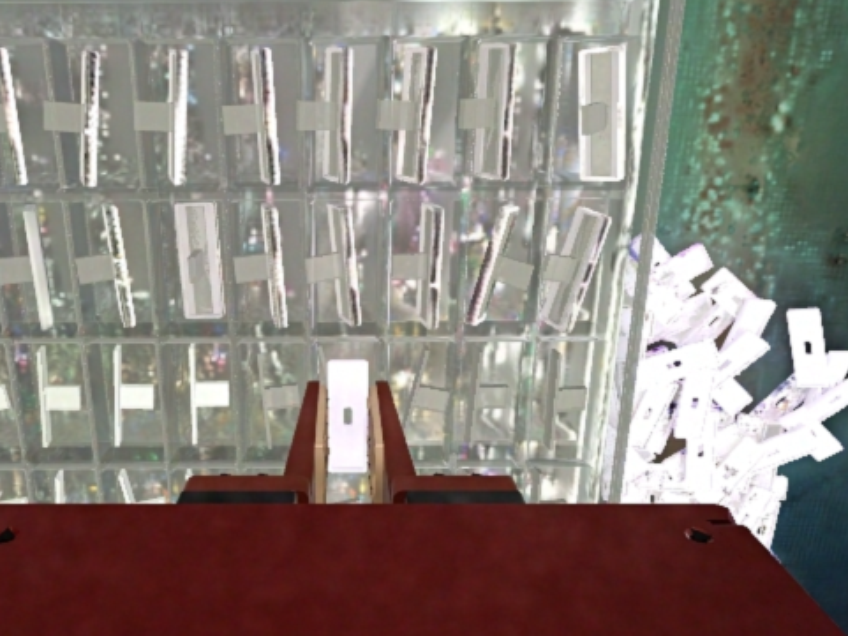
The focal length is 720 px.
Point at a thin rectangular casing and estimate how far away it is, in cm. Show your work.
Pixel: (584, 245)
Opposite edges: (547, 324), (588, 209)
Apparent size = √((588 − 547)² + (324 − 209)²) = 122 px
Actual size ≈ 3.6 cm
Depth = focal length × actual size ÷ apparent size = 720 × 3.6 ÷ 122 = 21.2 cm
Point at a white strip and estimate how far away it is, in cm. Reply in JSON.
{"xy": [790, 446], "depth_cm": 31.7}
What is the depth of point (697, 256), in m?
0.30
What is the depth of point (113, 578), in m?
0.11
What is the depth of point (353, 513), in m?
0.13
